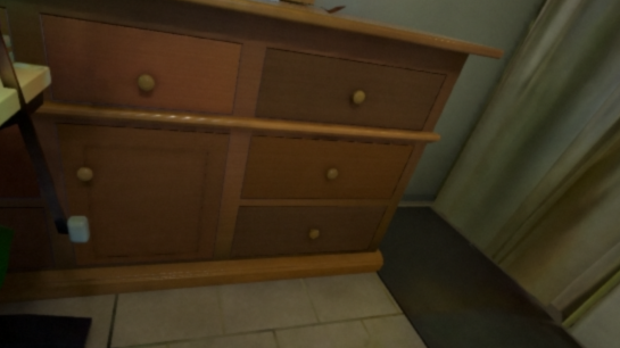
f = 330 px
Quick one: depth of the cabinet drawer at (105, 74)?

Seen from the camera, the cabinet drawer at (105, 74) lies at a depth of 71.6 centimeters.

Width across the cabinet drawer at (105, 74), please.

Edge to edge, the cabinet drawer at (105, 74) spans about 17.2 centimeters.

